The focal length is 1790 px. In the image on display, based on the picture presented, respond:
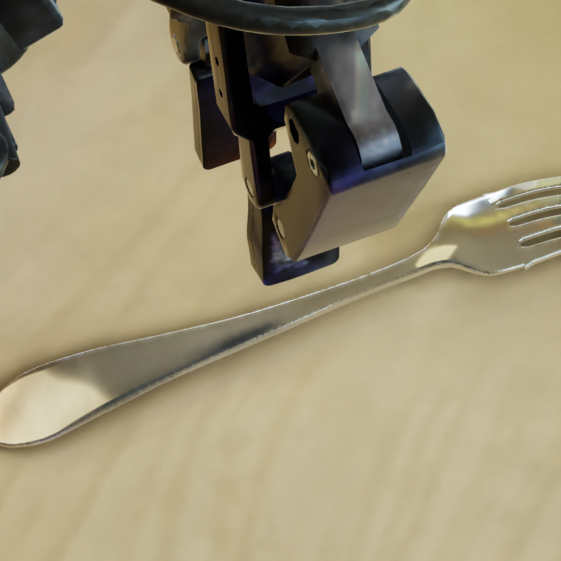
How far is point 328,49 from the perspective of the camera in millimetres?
368

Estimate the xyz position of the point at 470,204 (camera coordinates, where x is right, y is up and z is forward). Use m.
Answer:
(0.056, 0.023, 0.532)

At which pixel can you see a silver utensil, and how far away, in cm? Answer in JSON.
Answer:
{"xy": [142, 361], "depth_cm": 50.8}

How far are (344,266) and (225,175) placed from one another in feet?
0.16

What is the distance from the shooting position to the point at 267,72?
1.298ft

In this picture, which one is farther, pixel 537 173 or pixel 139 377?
pixel 537 173

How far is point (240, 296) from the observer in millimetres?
530

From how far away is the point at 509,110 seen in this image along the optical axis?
570 millimetres

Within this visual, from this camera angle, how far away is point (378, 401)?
0.51 meters

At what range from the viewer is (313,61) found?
1.214 feet

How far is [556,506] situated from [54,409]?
0.464 feet

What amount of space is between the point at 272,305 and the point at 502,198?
7.6 centimetres

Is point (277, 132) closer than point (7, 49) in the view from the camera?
No

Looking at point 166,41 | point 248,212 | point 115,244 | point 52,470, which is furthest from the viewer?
point 166,41

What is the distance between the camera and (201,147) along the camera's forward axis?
0.48m

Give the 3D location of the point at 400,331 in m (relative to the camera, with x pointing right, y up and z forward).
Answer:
(0.035, -0.015, 0.523)

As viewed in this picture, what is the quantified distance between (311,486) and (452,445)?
42 millimetres

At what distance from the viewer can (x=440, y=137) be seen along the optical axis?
14.38 inches
